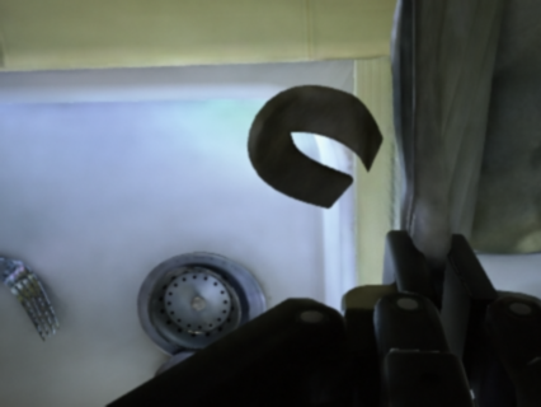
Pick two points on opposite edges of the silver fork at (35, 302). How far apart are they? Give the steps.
True span ≈ 7.3 cm
Edges: (5, 259), (53, 328)
Apparent span = √((53 - 5)² + (328 - 259)²) = 84 px
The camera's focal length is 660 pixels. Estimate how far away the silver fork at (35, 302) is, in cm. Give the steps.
Depth = focal length · true span / apparent span = 660 · 7.3 / 84 = 57.4 cm
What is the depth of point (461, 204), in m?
0.29
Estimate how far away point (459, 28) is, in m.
0.19
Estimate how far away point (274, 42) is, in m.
0.33
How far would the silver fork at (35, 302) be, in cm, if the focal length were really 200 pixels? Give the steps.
Depth = focal length · true span / apparent span = 200 · 7.3 / 84 = 17.4 cm
